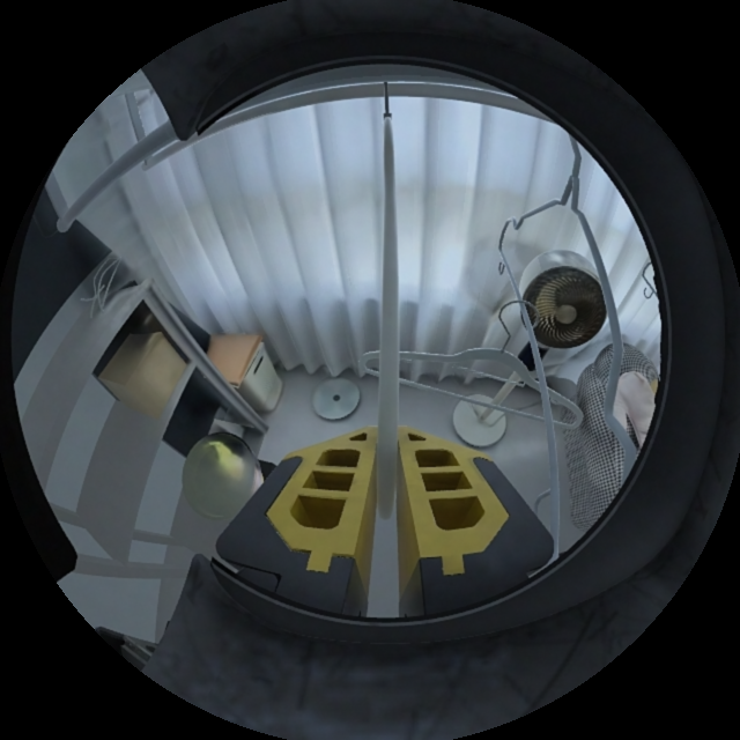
**Width of the round flat disc located at (x=342, y=401) please. Report lengths in centimeters.**
Maybe 29.7 cm.

